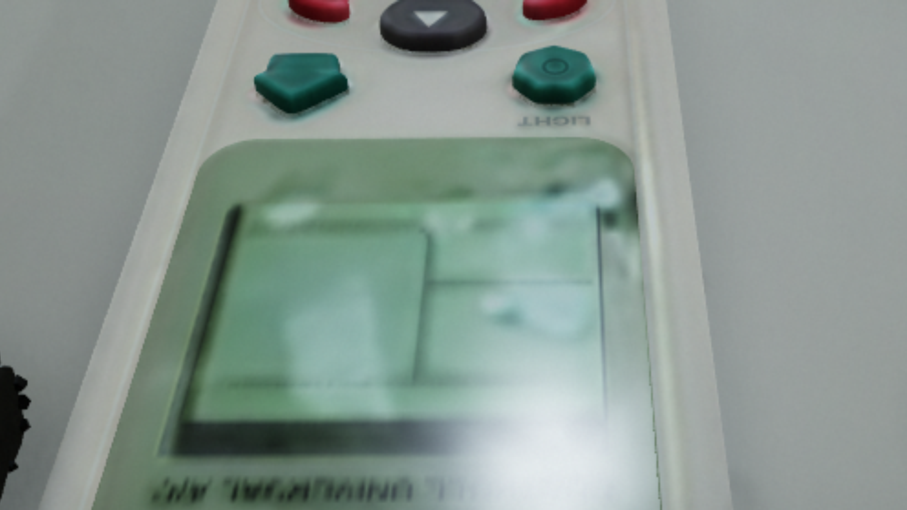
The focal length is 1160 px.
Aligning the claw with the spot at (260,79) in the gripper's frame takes 21mm to the left and 24mm up.
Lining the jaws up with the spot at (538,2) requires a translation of 5mm to the right and 30mm up.
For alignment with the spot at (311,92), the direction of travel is left.
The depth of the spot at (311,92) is 109mm.
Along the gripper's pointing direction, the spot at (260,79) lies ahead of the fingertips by 17mm.
